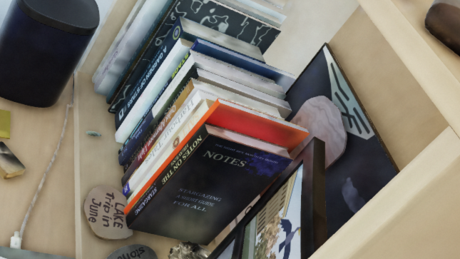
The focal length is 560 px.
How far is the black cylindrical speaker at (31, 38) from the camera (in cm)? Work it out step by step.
Real size ≈ 12.2 cm
Endpoints: (0, 25), (80, 59)
Size in the image = √((80 - 0)² + (59 - 25)²) = 87 px
Depth = focal length · real size / size in the image = 560 · 12.2 / 87 = 78.5 cm
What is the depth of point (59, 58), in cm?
79.3
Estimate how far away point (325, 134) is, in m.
0.675
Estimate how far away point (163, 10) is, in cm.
82.0
